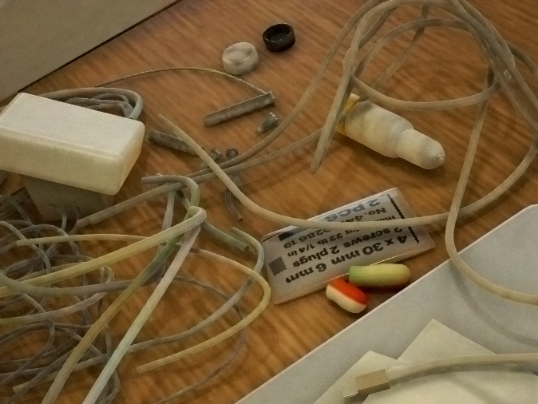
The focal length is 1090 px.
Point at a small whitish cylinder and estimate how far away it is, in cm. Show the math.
Location: (234, 56)
Edges: (223, 63), (256, 52)
Size in pixels = √((256 − 223)² + (63 − 52)²) = 35 px
Actual size ≈ 2.2 cm
Depth = focal length × actual size / size in pixels = 1090 × 2.2 / 35 = 68.5 cm
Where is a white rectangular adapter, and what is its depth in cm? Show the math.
Location: (65, 148)
Edges: (43, 219), (72, 104)
Size in pixels = √((72 − 43)² + (219 − 104)²) = 119 px
Actual size ≈ 6.8 cm
Depth = focal length × actual size / size in pixels = 1090 × 6.8 / 119 = 62.3 cm
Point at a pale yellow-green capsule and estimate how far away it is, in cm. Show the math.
Location: (386, 275)
Edges: (348, 276), (410, 276)
Size in pixels = 410 − 348 = 62 px
Actual size ≈ 2.9 cm
Depth = focal length × actual size / size in pixels = 1090 × 2.9 / 62 = 51.0 cm
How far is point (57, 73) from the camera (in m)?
0.723
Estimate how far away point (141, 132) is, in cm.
61.6
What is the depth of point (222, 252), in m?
0.564
